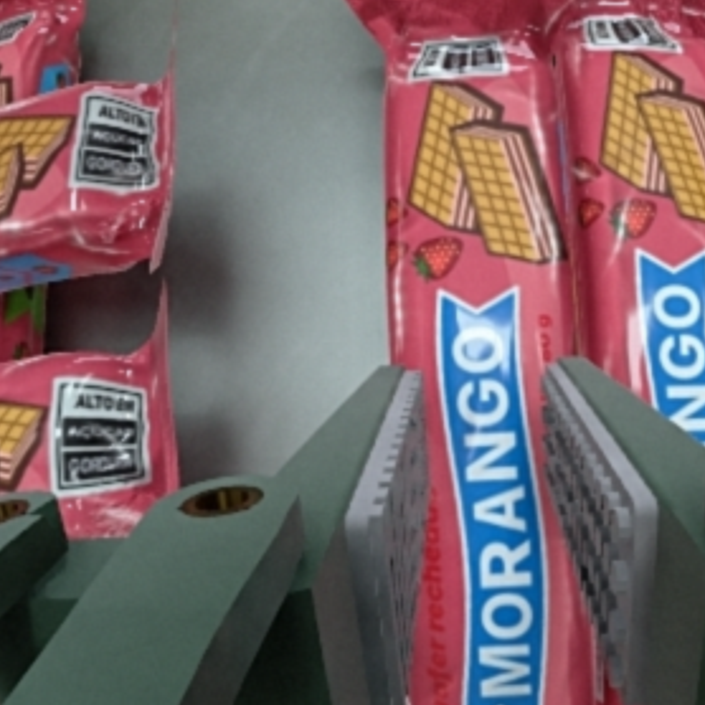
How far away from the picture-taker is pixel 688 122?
0.148 metres

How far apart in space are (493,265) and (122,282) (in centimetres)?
10.3

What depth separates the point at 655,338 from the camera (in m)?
0.140

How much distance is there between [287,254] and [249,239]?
0.012 m

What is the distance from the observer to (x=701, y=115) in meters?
0.148

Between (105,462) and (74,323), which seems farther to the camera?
(74,323)

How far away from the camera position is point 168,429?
4.98 inches

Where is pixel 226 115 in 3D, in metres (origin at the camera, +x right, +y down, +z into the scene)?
(-0.037, -0.068, 0.198)

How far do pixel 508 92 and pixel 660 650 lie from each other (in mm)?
134

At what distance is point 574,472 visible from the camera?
0.085 m

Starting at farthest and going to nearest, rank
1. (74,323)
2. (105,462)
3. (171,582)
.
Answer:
(74,323) → (105,462) → (171,582)

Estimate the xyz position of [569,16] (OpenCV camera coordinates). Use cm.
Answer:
(4.9, -8.6, 16.3)

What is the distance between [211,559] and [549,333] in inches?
4.60

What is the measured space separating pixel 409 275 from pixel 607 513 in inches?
3.80

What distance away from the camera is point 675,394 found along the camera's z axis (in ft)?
0.451

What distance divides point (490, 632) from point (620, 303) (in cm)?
7.4

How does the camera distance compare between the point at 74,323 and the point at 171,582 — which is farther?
the point at 74,323

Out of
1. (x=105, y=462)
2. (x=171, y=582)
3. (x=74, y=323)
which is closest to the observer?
(x=171, y=582)

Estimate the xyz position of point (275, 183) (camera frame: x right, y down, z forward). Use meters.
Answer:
(-0.022, -0.045, 0.191)

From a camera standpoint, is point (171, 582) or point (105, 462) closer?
point (171, 582)

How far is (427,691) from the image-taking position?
0.135 metres

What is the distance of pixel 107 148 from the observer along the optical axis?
14.5 centimetres

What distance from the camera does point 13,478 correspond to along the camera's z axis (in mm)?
131
